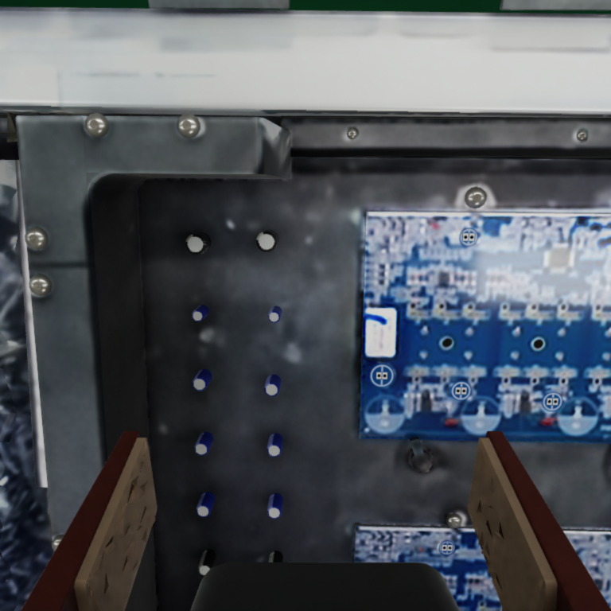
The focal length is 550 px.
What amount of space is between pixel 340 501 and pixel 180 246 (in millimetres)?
129

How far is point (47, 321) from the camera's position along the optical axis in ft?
0.594

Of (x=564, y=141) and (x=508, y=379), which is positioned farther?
(x=508, y=379)

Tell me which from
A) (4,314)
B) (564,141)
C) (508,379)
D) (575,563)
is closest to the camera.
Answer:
(575,563)

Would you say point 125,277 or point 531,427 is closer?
point 125,277

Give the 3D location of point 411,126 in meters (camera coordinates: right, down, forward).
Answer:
(0.040, -0.067, 0.206)

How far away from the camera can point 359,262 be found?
0.729ft

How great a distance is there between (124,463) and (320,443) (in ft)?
0.429

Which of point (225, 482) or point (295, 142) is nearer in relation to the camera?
point (295, 142)

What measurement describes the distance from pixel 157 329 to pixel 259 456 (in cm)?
7.0

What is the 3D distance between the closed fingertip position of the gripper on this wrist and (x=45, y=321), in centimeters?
10.6

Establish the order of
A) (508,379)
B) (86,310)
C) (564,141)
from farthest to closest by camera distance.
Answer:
(508,379) → (564,141) → (86,310)

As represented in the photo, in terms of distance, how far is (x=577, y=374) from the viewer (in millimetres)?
227

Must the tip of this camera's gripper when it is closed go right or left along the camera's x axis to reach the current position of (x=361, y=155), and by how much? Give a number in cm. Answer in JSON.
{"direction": "right", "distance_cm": 1.9}

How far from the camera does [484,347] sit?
0.226 m

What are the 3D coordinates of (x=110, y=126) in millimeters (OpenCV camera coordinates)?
(-59, -55, 169)

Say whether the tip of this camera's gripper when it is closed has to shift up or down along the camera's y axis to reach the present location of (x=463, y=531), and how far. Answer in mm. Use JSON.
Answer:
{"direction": "down", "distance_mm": 59}

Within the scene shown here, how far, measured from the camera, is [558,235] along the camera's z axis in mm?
217

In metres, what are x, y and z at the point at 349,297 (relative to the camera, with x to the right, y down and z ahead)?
(0.018, -0.003, 0.225)

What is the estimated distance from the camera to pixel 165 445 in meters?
0.239

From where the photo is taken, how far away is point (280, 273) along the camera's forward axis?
22.4 cm

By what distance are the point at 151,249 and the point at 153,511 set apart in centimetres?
12.0

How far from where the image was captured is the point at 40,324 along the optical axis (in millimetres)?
181

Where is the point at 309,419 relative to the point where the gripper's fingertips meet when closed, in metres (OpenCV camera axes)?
(0.000, 0.009, 0.104)

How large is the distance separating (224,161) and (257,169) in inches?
0.41

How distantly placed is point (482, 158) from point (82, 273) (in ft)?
0.489

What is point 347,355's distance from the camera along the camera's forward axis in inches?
9.04
